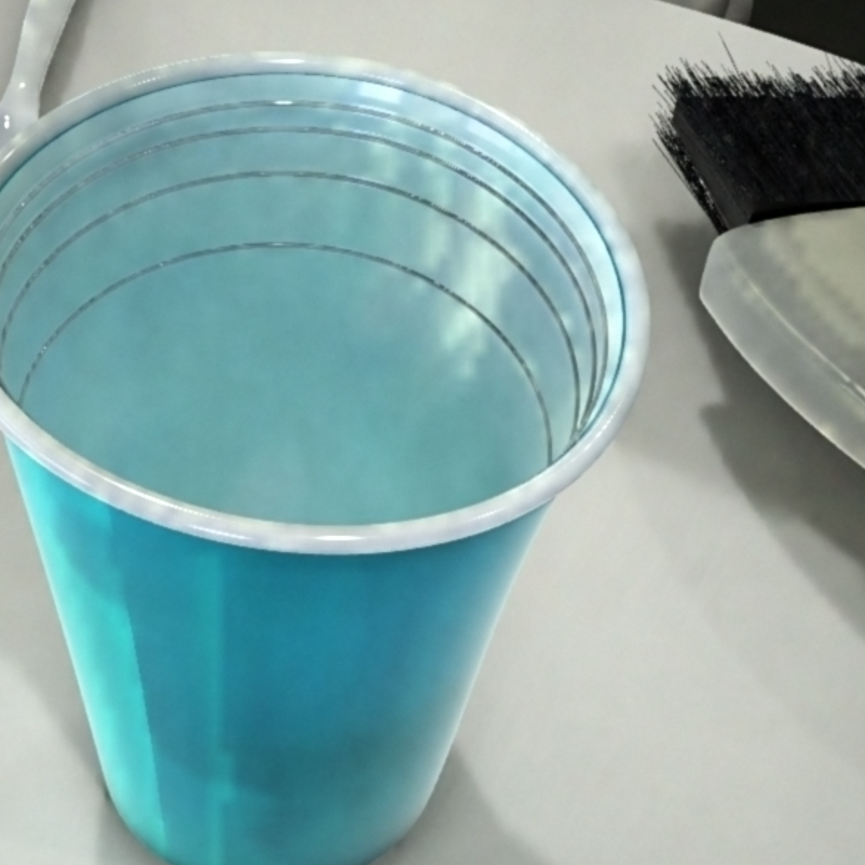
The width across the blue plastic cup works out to 89 millimetres.
